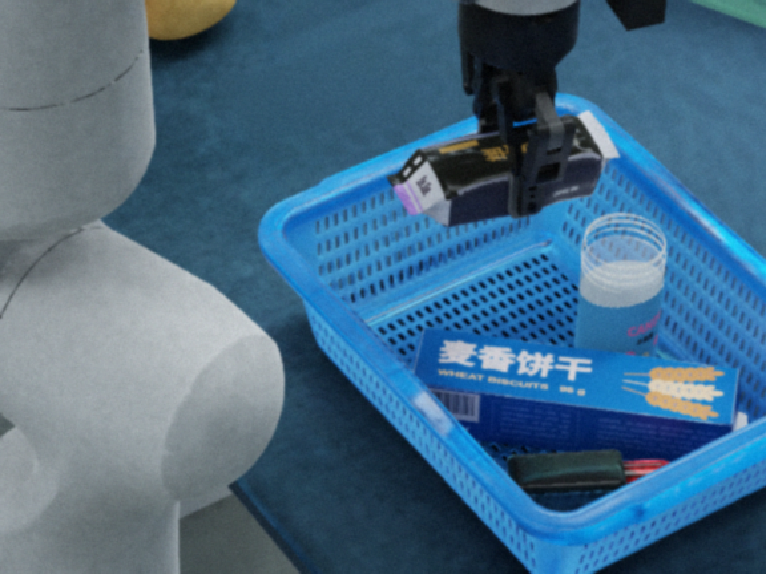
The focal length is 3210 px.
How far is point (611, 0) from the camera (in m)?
1.973
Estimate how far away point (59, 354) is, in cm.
157.6
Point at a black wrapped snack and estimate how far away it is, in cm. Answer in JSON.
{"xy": [446, 172], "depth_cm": 203.2}
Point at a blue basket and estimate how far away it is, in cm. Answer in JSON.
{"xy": [678, 494], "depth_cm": 191.8}
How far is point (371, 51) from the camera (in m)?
2.373
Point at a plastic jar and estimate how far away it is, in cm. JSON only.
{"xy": [621, 294], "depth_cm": 205.7}
